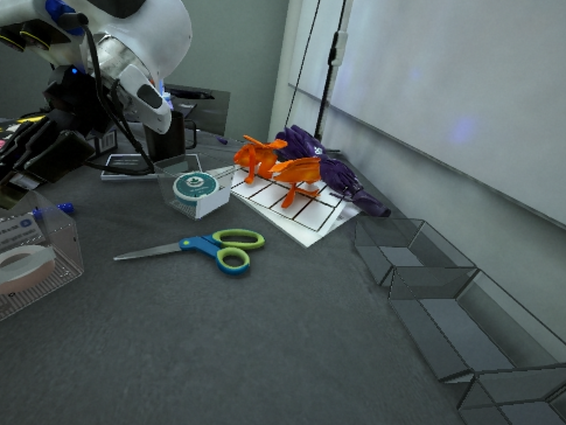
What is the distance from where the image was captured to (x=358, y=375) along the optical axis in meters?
0.228

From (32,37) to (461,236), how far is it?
0.603m

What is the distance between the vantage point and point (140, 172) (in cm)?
26.7

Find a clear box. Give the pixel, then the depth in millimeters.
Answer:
(215, 195), 365 millimeters

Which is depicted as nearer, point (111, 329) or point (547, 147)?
point (111, 329)

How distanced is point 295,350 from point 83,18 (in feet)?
1.166

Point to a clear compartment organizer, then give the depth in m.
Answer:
(495, 363), 0.269 m

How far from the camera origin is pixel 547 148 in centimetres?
30.5

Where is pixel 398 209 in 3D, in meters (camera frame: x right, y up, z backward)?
(0.253, 0.007, -0.534)

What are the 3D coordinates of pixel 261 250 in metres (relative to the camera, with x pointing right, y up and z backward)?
(-0.037, -0.058, -0.337)

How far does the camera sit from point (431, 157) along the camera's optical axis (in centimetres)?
46.1

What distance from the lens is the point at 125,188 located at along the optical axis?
39.8 cm

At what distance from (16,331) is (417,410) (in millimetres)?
375

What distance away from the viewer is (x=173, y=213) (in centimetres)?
36.8

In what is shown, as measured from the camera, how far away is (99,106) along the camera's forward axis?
0.244 metres

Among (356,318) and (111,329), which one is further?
(356,318)

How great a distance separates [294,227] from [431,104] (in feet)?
1.199

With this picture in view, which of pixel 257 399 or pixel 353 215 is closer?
pixel 257 399

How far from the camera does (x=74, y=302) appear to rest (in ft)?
0.708
